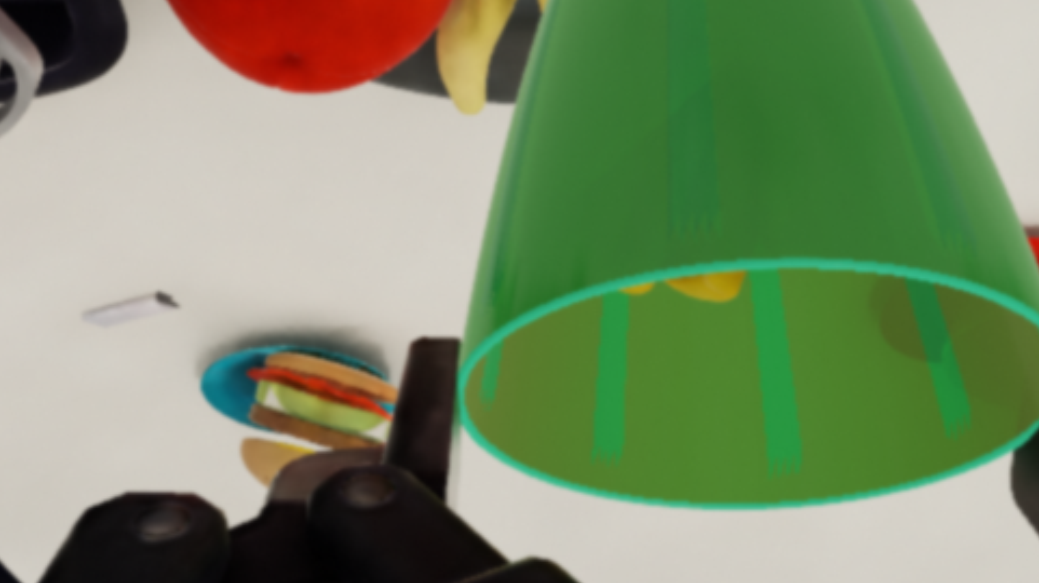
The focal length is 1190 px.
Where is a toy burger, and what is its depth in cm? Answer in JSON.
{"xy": [292, 398], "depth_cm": 54.2}
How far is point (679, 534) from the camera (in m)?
0.781
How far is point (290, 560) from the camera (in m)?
0.112
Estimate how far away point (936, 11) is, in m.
0.394
